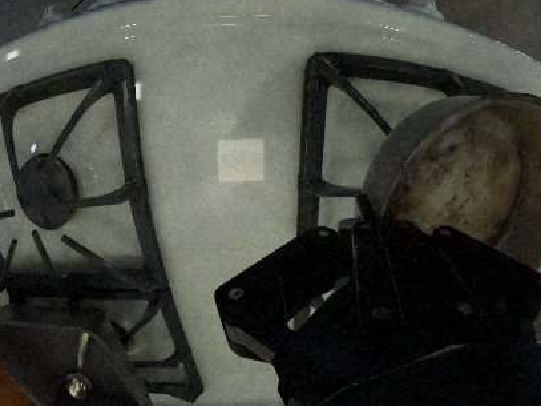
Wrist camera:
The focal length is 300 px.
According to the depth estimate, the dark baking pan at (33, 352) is 31.8 centimeters from the camera.
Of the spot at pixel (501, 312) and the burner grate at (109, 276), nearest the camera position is the spot at pixel (501, 312).
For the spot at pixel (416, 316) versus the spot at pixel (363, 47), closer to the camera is the spot at pixel (416, 316).
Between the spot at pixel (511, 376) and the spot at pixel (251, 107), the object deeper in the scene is the spot at pixel (251, 107).
